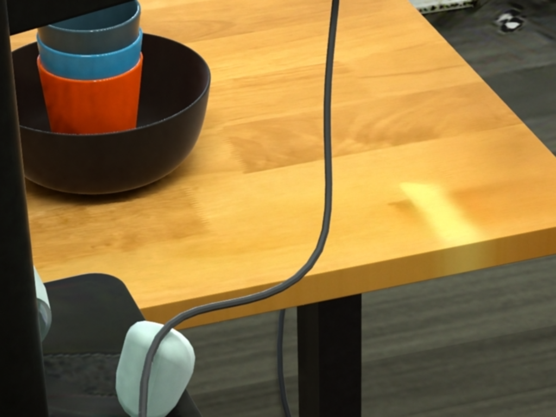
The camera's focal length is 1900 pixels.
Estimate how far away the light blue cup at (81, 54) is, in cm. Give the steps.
True span: about 7.2 cm
Edge pixels: (40, 57), (140, 52)
Apparent span = sqrt((140 - 40)^2 + (57 - 52)^2) = 100 px
Distance from the camera = focal length * true span / apparent span = 1900 * 7.2 / 100 = 136.8 cm
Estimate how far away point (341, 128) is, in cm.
146.7
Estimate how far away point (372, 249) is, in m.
1.32
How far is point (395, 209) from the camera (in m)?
1.36
